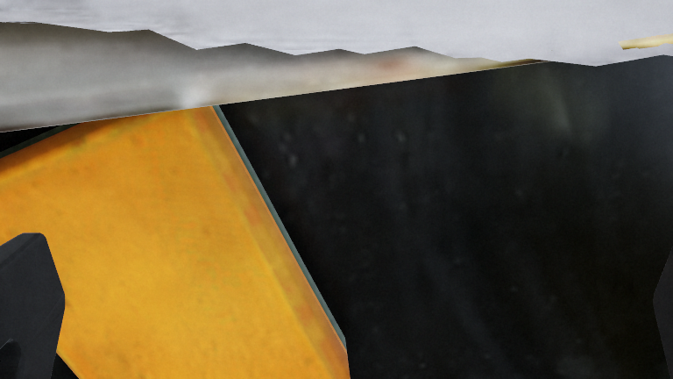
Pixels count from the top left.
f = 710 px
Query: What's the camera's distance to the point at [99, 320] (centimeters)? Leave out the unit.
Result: 19.5
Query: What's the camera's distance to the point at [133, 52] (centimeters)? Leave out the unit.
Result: 15.2
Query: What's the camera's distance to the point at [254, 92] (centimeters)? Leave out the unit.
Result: 14.3
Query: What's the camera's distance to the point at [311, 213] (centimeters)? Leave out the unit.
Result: 21.2
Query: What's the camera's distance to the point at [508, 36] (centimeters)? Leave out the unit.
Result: 14.1
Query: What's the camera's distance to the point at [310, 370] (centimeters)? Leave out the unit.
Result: 21.0
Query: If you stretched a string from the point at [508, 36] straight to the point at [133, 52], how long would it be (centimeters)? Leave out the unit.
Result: 7.8
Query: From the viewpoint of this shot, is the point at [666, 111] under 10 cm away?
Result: no
